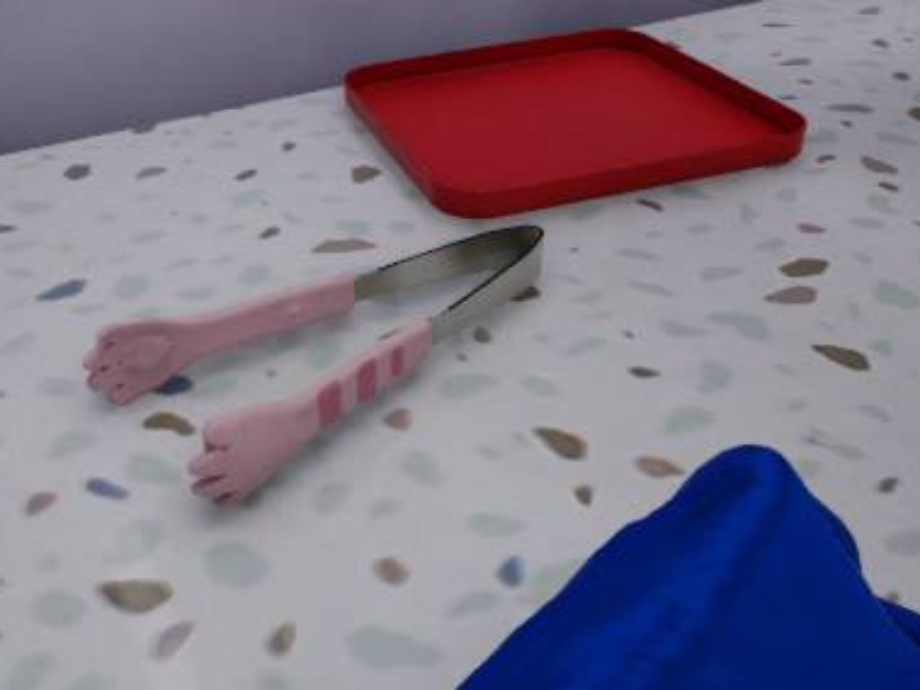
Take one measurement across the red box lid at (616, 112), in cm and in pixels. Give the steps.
Actual size ≈ 19.7 cm
Edge pixels: (383, 148), (757, 91)
Apparent size = √((757 − 383)² + (148 − 91)²) = 378 px
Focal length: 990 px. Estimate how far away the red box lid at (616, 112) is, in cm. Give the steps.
Depth = focal length × actual size ÷ apparent size = 990 × 19.7 ÷ 378 = 51.6 cm
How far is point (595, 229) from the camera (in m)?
0.417
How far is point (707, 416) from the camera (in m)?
0.310
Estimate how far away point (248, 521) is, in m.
0.284
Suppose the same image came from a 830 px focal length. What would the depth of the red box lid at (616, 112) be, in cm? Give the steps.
Depth = focal length × actual size ÷ apparent size = 830 × 19.7 ÷ 378 = 43.3 cm
